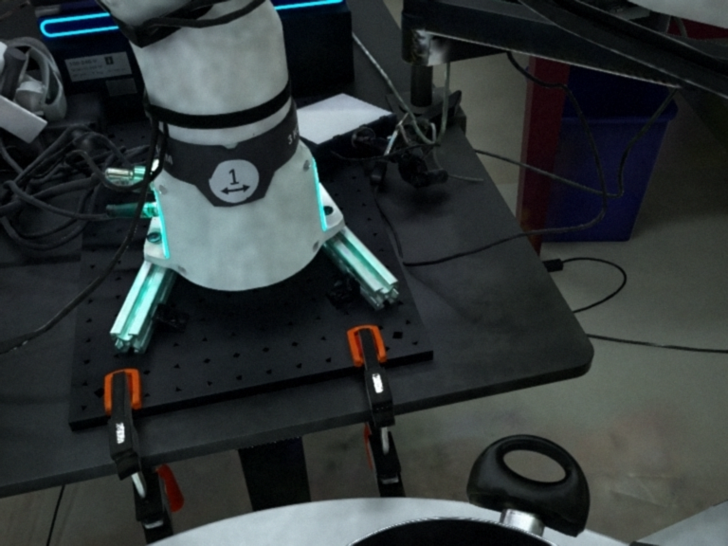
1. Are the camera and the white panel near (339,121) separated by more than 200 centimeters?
No
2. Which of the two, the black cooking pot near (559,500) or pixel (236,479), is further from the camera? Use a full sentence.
Between the black cooking pot near (559,500) and pixel (236,479), the greater distance from the camera belongs to pixel (236,479).
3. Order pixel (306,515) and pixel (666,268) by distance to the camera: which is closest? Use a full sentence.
Between pixel (306,515) and pixel (666,268), the one that comes first in depth is pixel (306,515).
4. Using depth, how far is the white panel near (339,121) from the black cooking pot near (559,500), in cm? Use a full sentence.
The distance of the white panel near (339,121) from the black cooking pot near (559,500) is about 51.0 centimeters.
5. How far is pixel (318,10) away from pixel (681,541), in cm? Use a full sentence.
A straight line from pixel (318,10) to pixel (681,541) would be 88.2 centimeters long.
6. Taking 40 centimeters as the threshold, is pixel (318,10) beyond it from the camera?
Yes
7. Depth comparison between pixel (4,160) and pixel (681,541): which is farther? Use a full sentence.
Looking at pixel (4,160) and pixel (681,541), the one further back is pixel (4,160).
